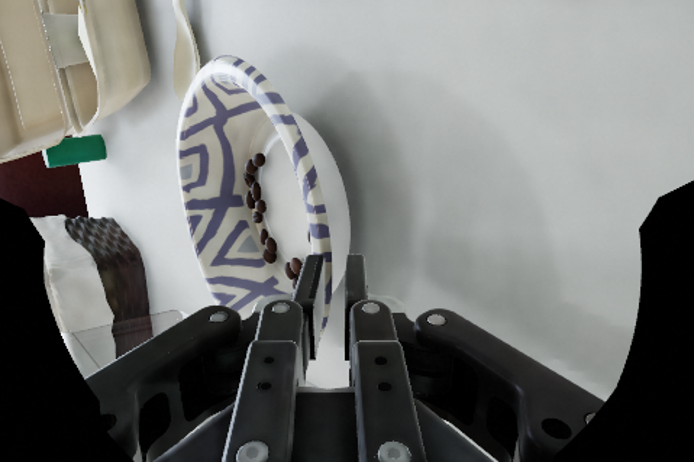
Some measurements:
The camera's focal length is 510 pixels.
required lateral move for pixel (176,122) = Left.
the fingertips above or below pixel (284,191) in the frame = Below.
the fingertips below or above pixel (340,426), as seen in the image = Above.
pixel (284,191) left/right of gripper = Left.
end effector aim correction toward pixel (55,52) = Left: 9 inches / up: 3 inches.
